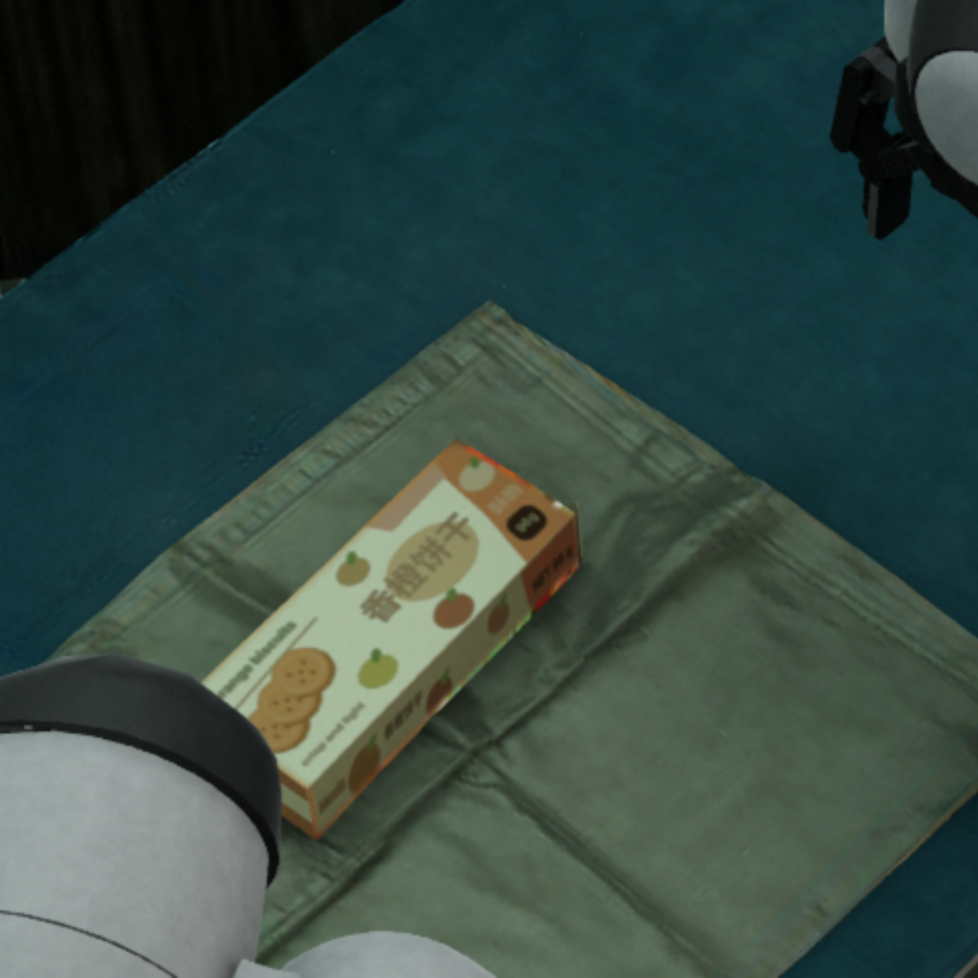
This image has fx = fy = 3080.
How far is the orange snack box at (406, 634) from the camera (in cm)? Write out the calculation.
Real span: about 9.9 cm
Edge pixels: (330, 558), (460, 688)
Span in the image = sqrt((460 - 330)^2 + (688 - 558)^2) = 184 px
Depth = focal length * real span / span in the image = 3080 * 9.9 / 184 = 165.7 cm
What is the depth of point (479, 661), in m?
1.667
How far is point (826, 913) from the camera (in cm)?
156.3
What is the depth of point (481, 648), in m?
1.661
